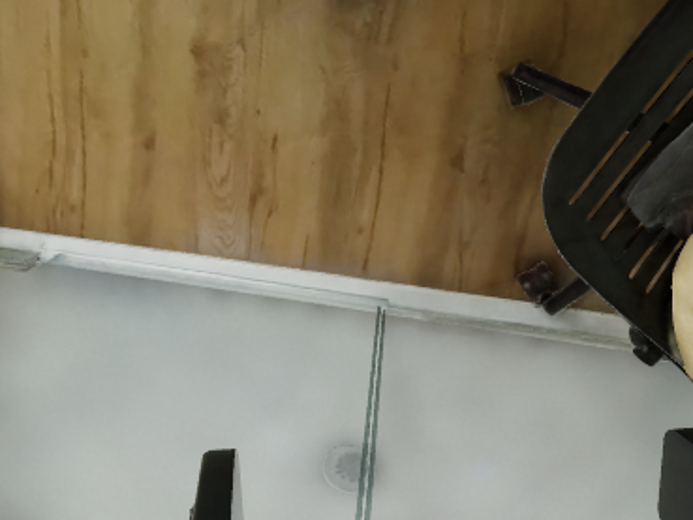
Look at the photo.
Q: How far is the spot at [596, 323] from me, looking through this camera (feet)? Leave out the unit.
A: 4.5
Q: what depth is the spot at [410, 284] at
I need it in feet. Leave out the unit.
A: 4.6
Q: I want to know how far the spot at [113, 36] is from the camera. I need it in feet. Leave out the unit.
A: 4.3
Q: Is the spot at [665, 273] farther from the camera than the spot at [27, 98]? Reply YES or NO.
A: NO
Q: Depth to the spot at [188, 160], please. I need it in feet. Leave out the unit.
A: 4.5
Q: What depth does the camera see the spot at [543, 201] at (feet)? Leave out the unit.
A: 2.8
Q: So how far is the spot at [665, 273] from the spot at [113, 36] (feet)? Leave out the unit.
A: 3.1
